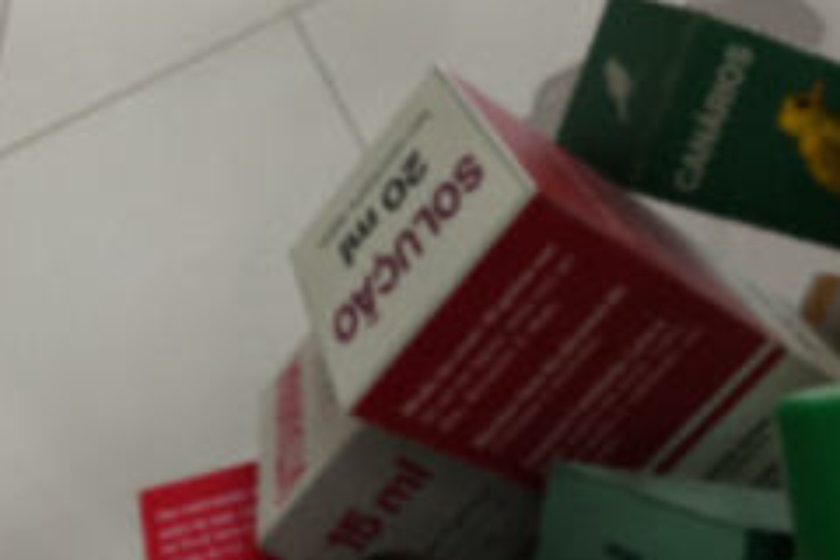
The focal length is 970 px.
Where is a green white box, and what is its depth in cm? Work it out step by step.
Position in the image: (824, 148)
Opposite edges: (733, 219), (784, 42)
Size in pixels = sqrt((784 - 733)^2 + (219 - 42)^2) = 184 px
Real size: about 2.7 cm
Depth = focal length * real size / size in pixels = 970 * 2.7 / 184 = 14.2 cm
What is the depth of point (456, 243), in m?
0.118
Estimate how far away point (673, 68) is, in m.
0.136
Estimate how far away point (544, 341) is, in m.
0.125
